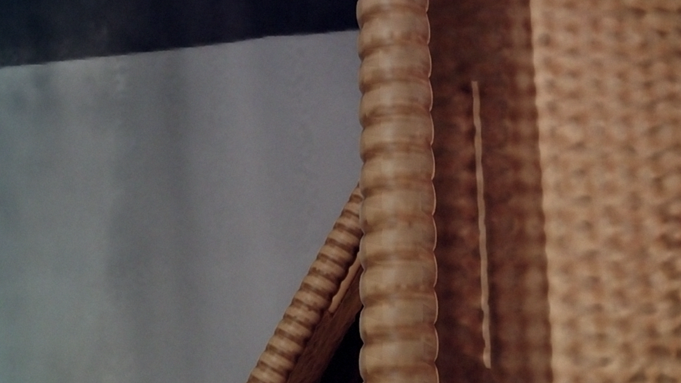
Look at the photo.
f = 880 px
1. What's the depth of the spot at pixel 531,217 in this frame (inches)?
That's 11.2 inches.
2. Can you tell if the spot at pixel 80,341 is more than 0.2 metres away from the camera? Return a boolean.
true
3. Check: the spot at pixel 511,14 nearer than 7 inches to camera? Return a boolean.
false
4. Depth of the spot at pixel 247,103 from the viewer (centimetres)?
That's 43.9 centimetres.
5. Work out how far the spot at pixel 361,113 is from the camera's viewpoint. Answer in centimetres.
The depth is 17.2 centimetres.
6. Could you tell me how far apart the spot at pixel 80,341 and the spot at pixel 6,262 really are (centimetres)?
roughly 5.4 centimetres
